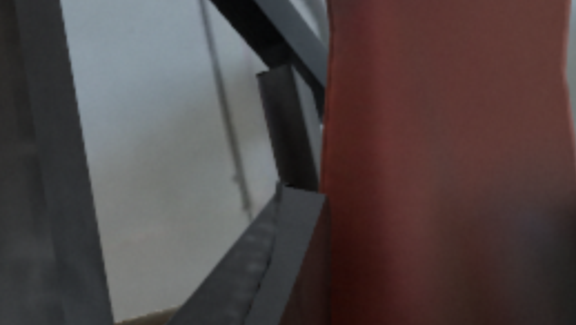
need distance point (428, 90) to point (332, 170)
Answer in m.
0.013 m
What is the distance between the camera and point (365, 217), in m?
0.150 m
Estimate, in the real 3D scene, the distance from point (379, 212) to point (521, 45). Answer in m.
0.023 m
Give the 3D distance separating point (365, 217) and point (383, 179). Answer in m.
0.004 m
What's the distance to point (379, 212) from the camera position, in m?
0.150 m
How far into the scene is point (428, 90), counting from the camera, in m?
0.154 m
